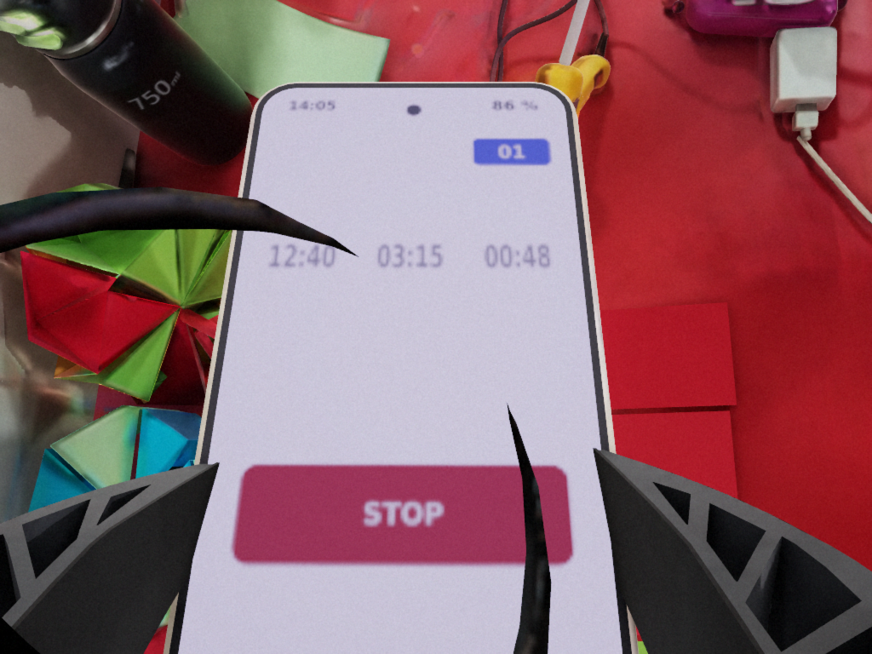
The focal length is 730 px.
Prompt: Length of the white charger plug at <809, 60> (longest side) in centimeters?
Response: About 8.2cm

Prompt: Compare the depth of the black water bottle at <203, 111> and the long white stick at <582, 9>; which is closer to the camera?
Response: The long white stick

